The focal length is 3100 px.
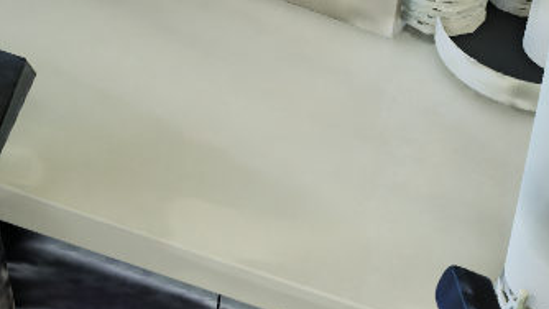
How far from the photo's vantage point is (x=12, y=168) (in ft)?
9.14

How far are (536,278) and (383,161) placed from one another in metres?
0.28

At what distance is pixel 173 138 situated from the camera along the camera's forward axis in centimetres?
284.4

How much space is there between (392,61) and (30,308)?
428mm

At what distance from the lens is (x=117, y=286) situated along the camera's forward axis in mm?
2787

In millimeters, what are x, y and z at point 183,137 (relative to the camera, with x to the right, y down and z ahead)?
(-84, -16, 2847)

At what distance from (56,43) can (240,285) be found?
0.37m

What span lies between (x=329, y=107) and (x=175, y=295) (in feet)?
0.85

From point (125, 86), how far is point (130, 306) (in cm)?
22.9

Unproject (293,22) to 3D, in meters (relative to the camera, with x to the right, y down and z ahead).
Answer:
(0.018, -0.128, 3.013)

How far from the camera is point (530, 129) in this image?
2.91 metres

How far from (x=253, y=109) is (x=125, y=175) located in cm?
16.3

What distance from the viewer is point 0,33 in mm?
2953

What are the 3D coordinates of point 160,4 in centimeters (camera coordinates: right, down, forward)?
(-11.1, -14.6, 301.7)

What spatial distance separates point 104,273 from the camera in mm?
2785

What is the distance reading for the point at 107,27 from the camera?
297.8 centimetres

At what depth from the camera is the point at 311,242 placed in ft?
8.99

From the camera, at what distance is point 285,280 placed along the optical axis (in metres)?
2.69
